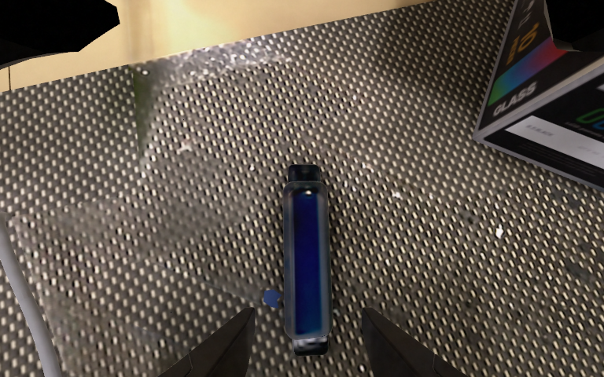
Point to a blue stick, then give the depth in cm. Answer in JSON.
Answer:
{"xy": [310, 274], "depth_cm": 13.6}

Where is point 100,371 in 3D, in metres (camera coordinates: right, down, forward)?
(-0.116, 0.106, 0.135)

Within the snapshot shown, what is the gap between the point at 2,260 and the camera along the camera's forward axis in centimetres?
12.0

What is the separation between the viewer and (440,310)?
150mm

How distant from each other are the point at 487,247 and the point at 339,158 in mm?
117

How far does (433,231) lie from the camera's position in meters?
0.160

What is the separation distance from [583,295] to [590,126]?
11.2 cm

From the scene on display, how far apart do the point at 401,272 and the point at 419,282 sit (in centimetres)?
1.3

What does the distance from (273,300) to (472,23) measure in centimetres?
26.9

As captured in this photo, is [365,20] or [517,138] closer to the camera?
[517,138]

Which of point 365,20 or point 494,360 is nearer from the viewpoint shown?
point 494,360

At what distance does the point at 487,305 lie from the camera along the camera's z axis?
152 millimetres

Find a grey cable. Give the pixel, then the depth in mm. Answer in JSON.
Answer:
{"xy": [31, 303], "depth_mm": 117}

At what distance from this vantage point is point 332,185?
164 millimetres

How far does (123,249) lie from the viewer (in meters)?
0.149

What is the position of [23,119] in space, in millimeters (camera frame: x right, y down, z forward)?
(-195, -48, 164)

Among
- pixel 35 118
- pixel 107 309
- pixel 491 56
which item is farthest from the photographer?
pixel 491 56

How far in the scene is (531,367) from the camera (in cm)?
14.5

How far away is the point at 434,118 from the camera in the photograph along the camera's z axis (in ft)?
0.584
